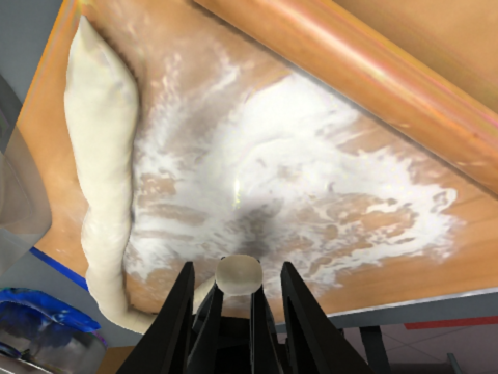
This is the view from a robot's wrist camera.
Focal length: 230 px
Can you tell how far the wooden rolling pin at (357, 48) is from the camera (inches)?
=> 3.5 inches
How far forward is the long cream dough rope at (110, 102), measured from the fingertips along where the gripper points (inches)?
=> 2.6 inches
Point (296, 85): how far in front of the fingers, along the direction the hand points (inches)?
=> 2.7 inches
Give the along-axis distance from the fingertip plane to point (176, 274). Give it in inches.
=> 2.9 inches
gripper axis vs the long cream dough rope: inside 2 inches? Write 1 for yes and 0 for no.
=> 0
distance left right from fingers to the wooden rolling pin (inches)?
=> 1.8 inches right
